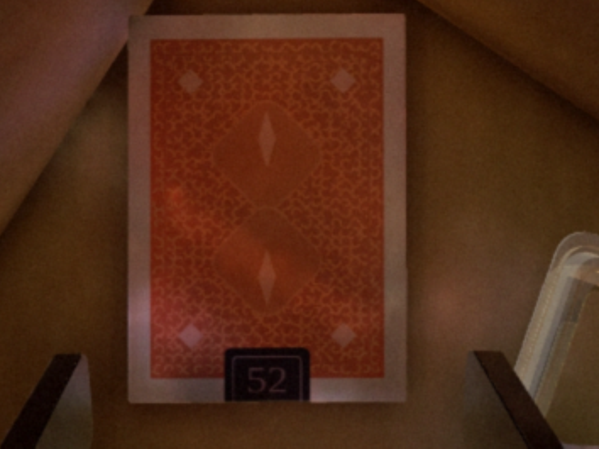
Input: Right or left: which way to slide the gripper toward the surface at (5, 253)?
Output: left
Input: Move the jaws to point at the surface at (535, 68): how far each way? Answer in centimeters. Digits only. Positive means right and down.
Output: [6.6, -6.4]
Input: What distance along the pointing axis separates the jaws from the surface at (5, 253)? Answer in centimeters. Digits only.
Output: 2.8
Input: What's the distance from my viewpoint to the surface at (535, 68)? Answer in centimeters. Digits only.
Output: 16.3
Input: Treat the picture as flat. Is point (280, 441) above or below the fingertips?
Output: below
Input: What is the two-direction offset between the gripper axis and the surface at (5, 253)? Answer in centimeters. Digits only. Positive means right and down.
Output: [-7.1, -1.7]
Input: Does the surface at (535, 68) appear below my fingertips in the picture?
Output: no
